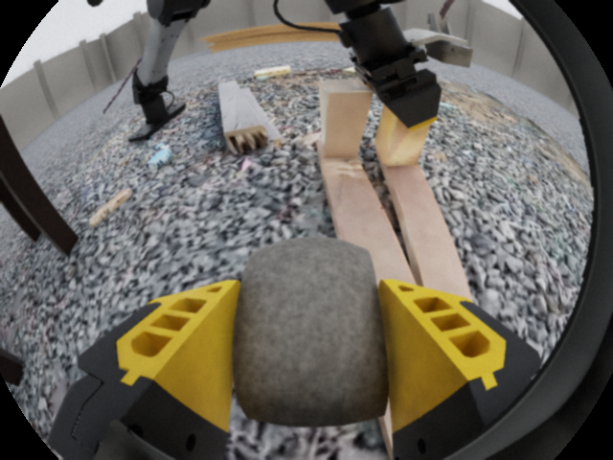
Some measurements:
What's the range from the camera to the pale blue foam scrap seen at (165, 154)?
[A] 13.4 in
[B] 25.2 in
A

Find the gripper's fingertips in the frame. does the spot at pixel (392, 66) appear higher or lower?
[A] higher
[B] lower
A

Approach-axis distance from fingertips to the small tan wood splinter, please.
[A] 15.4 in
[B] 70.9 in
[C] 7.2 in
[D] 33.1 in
C

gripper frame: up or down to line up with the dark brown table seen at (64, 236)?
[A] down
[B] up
A

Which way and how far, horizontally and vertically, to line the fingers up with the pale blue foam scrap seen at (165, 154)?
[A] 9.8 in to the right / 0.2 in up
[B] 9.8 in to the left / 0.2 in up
B

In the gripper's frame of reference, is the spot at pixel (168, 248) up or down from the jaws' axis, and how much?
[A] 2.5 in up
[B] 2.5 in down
B

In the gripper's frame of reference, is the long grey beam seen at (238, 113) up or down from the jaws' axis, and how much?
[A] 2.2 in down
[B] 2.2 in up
B

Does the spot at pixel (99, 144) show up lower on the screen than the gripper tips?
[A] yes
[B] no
B

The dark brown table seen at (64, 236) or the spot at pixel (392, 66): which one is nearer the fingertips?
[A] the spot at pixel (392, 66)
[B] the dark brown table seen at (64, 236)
A

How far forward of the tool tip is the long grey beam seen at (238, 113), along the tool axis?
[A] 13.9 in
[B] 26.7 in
A

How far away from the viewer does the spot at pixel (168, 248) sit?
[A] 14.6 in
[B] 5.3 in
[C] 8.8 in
C

